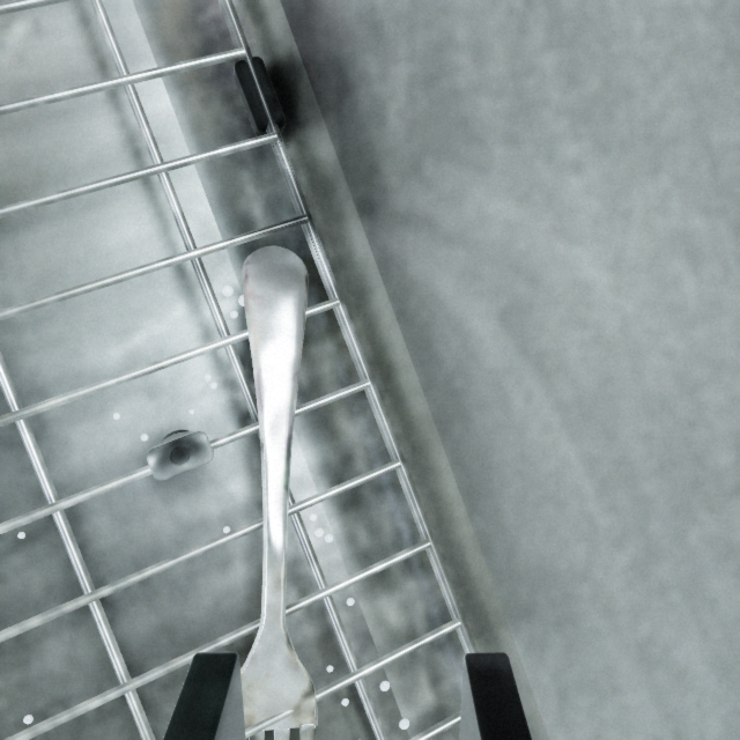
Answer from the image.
(1) What's the distance from my viewpoint to the steel fork seen at (x=282, y=683)? Use centimetres.
Solution: 18.9
(2) What's the distance from my viewpoint to the point at (x=704, y=465)? Use centimetres.
Solution: 10.6
(3) What's the distance from my viewpoint to the point at (x=197, y=318)? Use centimetres.
Solution: 21.7
(4) What's the distance from my viewpoint to the wire grid seen at (x=261, y=115)? Use centimetres.
Solution: 20.2
(5) What's the distance from my viewpoint to the point at (x=318, y=567)? Use centimetres.
Solution: 19.7
(6) What's the distance from my viewpoint to the point at (x=665, y=480)? Use centimetres.
Solution: 11.6
(7) Find the distance between the point at (x=427, y=494) and the camera. Use centimetres.
Solution: 21.5
